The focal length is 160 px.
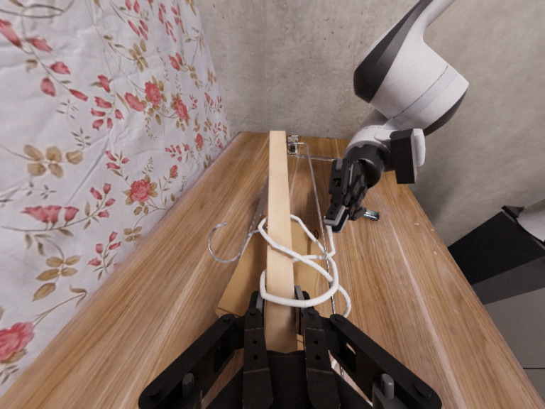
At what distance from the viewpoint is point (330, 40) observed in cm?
60.2

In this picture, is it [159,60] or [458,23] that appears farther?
[458,23]

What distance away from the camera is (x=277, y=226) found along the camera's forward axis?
0.614 ft

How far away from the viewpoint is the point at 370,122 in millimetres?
340

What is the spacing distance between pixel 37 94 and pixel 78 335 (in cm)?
37.9

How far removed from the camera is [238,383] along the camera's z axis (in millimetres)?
76

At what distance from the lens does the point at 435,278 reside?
1.102ft

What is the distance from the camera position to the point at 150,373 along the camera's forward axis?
238mm

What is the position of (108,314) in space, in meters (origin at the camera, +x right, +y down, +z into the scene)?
(-0.296, 0.199, 0.290)

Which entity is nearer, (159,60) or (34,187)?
(34,187)

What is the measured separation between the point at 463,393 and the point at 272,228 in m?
0.360

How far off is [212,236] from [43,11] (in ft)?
1.422

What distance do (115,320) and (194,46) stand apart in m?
0.783

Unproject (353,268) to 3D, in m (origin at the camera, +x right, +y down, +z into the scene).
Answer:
(0.177, 0.140, 0.350)

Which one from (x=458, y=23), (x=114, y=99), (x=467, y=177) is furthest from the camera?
(x=467, y=177)

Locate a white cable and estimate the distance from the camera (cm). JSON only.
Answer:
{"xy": [297, 257], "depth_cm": 15.7}

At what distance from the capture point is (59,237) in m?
0.267

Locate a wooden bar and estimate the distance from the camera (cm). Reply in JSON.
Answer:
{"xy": [278, 199], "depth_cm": 20.6}

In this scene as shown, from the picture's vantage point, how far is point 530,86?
22.91 inches
